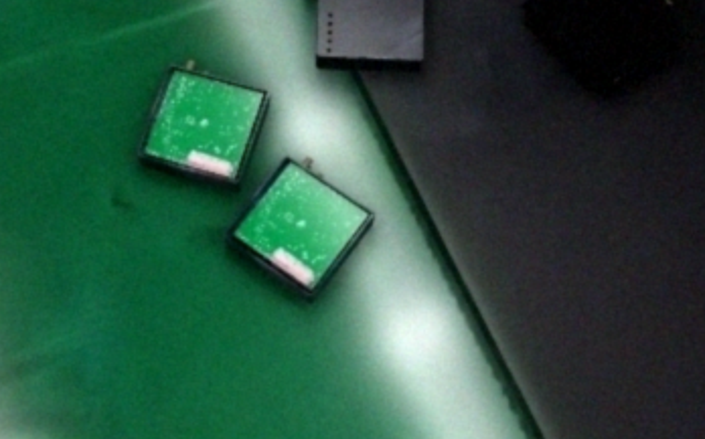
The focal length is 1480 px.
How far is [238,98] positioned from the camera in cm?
153.9

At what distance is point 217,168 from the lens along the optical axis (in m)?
1.511

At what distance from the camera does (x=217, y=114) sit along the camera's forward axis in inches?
60.32

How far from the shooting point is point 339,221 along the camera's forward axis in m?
1.493

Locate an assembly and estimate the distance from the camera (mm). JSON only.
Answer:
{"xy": [262, 110], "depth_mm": 1530}

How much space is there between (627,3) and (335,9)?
0.979 feet

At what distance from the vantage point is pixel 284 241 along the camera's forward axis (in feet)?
4.872

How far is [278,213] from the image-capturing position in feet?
4.906

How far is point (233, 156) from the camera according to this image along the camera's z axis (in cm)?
151.6

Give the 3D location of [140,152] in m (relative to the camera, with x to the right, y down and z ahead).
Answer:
(-0.219, -0.069, 1.519)

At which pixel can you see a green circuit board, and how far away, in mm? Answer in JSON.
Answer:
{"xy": [213, 110], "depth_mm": 1534}

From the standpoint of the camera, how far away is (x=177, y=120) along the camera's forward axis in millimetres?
1529

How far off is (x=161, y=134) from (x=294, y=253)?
191 mm

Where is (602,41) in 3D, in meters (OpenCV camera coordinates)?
(0.252, -0.180, 1.502)
